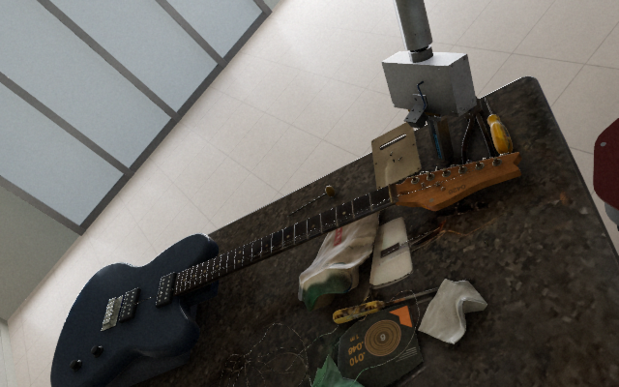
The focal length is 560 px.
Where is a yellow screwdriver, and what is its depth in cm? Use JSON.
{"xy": [339, 315], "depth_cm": 85.9}
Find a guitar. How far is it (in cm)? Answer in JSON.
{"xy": [153, 291], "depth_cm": 109.1}
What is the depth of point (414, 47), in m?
0.833
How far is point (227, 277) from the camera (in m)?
1.130
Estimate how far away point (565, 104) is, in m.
1.858
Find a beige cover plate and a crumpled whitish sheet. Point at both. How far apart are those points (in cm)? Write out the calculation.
Beige cover plate: at (404, 169), depth ~ 98.8 cm
Crumpled whitish sheet: at (438, 320), depth ~ 75.4 cm
Gap across the image ~ 21.5 cm
Depth gap = 98.8 - 75.4 = 23.4 cm
Distance = sqrt(gap across the image**2 + depth gap**2) = sqrt(21.5**2 + 23.4**2) = 31.8 cm
